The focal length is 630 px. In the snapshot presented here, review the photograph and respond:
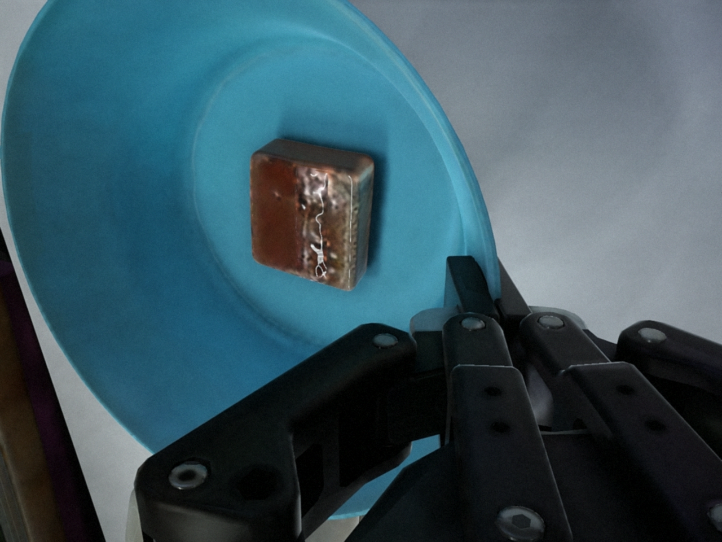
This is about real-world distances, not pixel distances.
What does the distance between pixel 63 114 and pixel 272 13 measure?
85mm

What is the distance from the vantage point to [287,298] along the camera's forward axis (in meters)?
0.26

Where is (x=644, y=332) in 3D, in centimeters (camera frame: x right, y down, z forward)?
(5.5, 1.2, 12.4)

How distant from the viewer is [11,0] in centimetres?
31.4

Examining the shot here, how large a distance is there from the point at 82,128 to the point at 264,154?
0.210ft

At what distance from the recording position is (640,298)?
24.6 centimetres

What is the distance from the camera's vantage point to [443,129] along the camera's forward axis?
13.6 centimetres

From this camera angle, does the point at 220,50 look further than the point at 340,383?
Yes

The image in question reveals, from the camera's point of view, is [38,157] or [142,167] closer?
[38,157]

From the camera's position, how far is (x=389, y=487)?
9.6 cm

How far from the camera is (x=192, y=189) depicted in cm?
26.3

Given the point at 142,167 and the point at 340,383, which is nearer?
the point at 340,383

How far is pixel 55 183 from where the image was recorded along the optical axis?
226mm

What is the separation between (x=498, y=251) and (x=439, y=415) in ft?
0.48

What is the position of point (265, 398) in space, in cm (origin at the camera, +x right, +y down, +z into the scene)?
(-1.6, 2.1, 10.5)

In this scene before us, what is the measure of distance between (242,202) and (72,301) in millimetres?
74

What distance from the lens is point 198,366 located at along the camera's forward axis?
251 mm

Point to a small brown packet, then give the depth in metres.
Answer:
(312, 221), 0.218 metres
